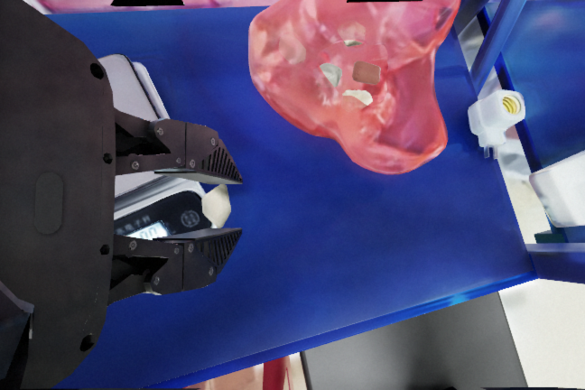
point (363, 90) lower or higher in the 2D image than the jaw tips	Higher.
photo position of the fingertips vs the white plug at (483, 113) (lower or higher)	Lower.
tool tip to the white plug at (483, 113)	31.5 centimetres.
